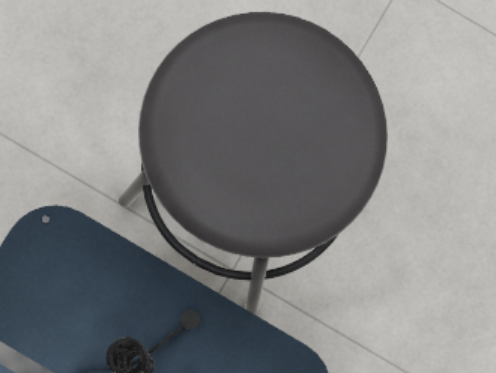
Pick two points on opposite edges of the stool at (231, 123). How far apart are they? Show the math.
Physical size ≈ 32.0 cm
Edges: (159, 63), (351, 223)
Apparent size = √((351 - 159)² + (223 - 63)²) = 250 px
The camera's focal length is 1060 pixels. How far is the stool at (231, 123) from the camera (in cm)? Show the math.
Distance from the camera = focal length × physical size / apparent size = 1060 × 32.0 / 250 = 135.7 cm
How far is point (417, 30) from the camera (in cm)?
186.8
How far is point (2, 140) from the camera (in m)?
1.791
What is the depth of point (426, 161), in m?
1.844
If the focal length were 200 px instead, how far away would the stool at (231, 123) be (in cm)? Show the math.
Distance from the camera = focal length × physical size / apparent size = 200 × 32.0 / 250 = 25.6 cm
